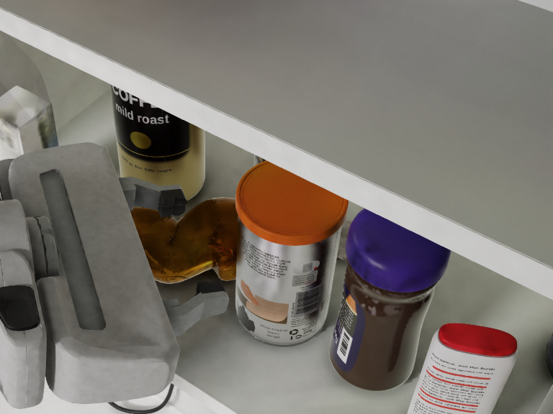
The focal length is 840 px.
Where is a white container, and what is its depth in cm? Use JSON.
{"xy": [471, 384], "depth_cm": 52.3}
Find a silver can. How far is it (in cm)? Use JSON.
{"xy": [298, 280], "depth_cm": 58.3}
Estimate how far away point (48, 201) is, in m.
0.567
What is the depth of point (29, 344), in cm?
46.1
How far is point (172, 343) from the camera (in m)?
0.492
